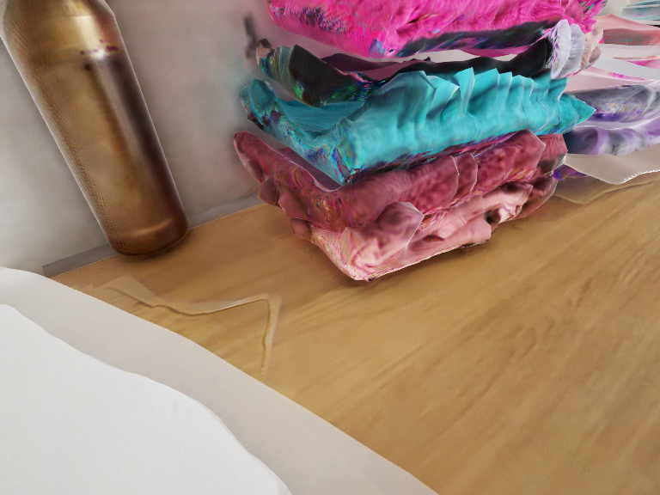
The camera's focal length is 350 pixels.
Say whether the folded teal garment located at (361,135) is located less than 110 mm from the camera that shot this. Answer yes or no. No
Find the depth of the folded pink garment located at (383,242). 186 mm
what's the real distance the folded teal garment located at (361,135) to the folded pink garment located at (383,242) 56 mm
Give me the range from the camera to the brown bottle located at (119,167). 218 mm
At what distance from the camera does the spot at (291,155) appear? 297 mm
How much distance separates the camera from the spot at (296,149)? 233 mm
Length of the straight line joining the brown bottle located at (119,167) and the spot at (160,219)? 43 mm
